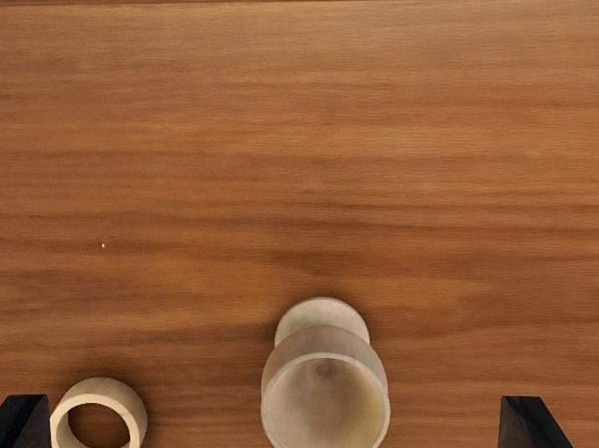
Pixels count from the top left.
- the wooden cup distance from fingertips: 0.136 metres.
- gripper nearer the surface at [291, 344] vs the wooden ring: The surface at [291, 344].
- the surface at [515, 200] left/right of gripper: Right.
- the surface at [515, 200] depth along approach from the fingertips: 0.147 metres.
